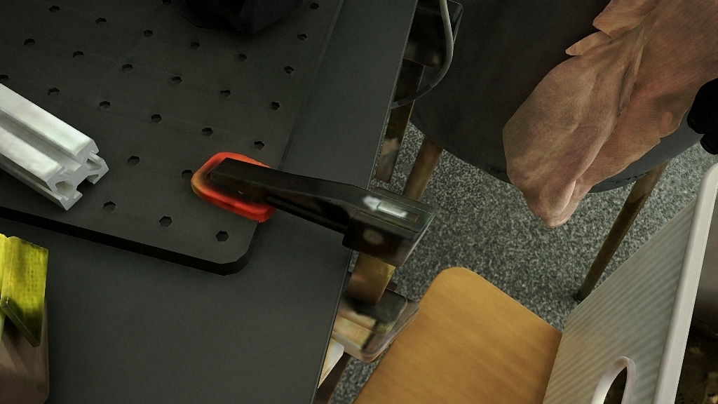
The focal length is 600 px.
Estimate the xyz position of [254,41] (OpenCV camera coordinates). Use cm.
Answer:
(-5.5, -8.6, 31.7)

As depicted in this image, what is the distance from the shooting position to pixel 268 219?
0.914 ft

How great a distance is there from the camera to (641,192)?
38.44 inches

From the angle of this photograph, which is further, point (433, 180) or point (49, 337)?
point (433, 180)

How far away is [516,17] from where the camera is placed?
0.545 m

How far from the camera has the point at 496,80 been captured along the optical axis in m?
0.619

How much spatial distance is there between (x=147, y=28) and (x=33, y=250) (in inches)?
5.72

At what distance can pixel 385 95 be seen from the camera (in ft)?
1.068

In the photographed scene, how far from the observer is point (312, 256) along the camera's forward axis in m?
0.272

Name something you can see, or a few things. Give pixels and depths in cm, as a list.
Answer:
- silver aluminium profiles [69, 162]: 24.7 cm
- pale pink cloth [660, 73]: 51.0 cm
- clamp [365, 224]: 23.7 cm

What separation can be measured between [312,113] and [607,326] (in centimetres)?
18.4

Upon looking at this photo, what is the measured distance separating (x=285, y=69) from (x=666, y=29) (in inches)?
12.71

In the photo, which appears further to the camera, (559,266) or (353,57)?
(559,266)

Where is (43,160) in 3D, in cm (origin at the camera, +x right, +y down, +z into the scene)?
(-12.5, -1.6, 23.7)

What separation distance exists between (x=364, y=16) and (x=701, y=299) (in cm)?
25.1

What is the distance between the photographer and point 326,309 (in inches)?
10.22

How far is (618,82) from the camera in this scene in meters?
0.512

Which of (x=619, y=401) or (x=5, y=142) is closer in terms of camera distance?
(x=5, y=142)
